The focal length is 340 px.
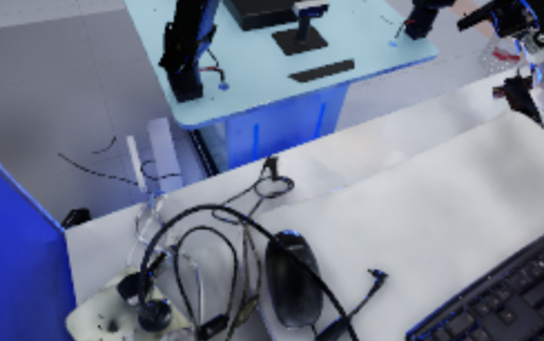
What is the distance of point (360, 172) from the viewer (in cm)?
58.3

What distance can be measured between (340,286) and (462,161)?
0.30 metres

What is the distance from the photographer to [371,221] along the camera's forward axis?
46.8 cm

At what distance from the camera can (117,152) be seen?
57.83 inches

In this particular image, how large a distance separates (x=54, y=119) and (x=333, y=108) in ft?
4.03

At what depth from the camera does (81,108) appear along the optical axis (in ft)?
5.23

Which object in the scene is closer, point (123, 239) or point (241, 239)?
point (241, 239)

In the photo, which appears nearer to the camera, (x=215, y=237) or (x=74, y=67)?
(x=215, y=237)

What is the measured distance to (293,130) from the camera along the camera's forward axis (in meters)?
1.07

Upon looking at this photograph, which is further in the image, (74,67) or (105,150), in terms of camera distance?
(74,67)

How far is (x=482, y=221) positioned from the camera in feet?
1.56

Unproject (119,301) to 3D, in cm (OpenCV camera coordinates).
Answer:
(-17.3, 15.0, 42.8)

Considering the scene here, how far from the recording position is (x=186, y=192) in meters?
0.55

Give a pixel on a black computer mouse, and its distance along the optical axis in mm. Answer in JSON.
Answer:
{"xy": [284, 288], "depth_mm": 383}

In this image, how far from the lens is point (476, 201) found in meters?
0.49

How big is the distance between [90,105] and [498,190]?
163.5 centimetres

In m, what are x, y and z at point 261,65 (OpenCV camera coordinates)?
(-0.016, -0.236, 0.745)

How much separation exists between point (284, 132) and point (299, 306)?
73.4 cm
